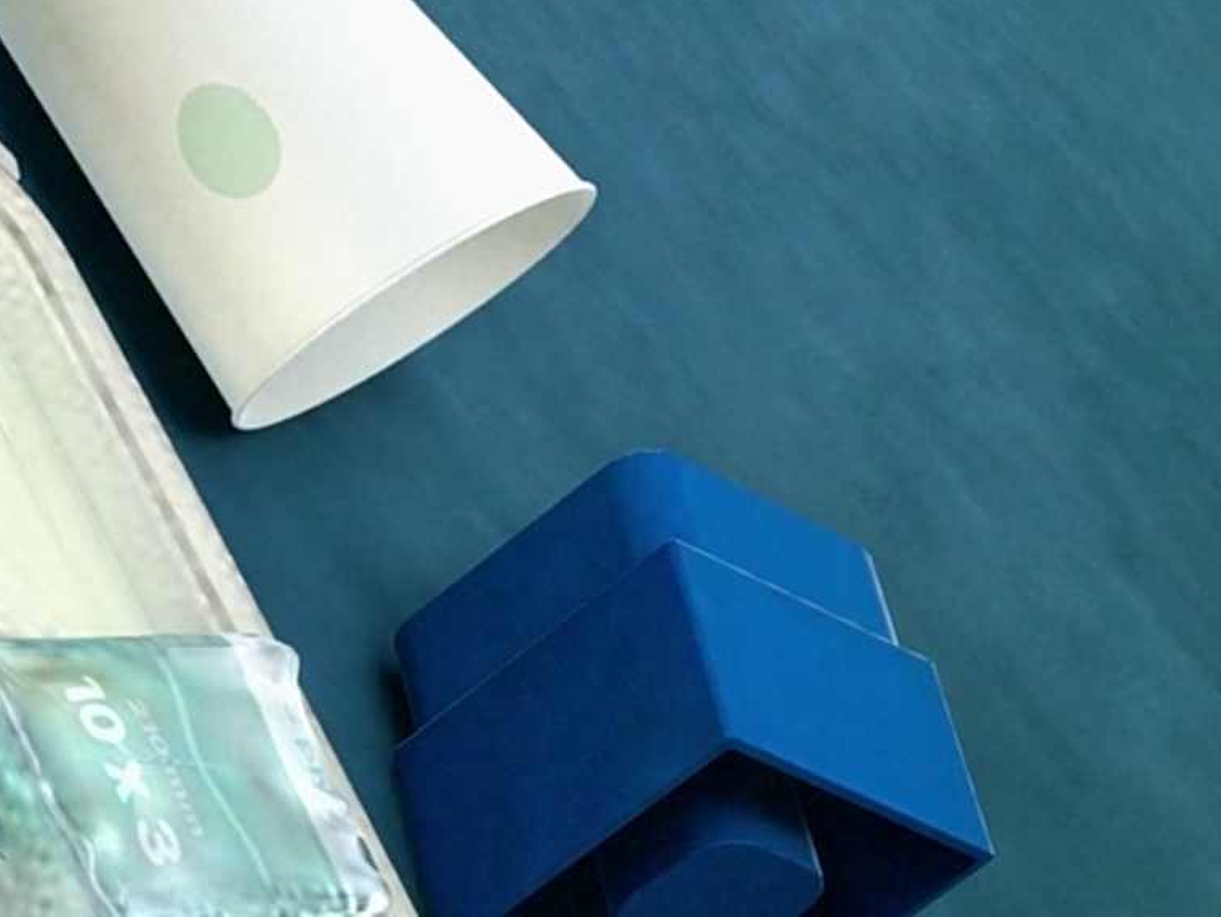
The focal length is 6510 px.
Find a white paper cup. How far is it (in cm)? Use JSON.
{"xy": [265, 68], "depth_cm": 101.4}
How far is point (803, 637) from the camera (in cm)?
99.5
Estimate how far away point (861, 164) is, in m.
1.27
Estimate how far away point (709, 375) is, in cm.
117.1
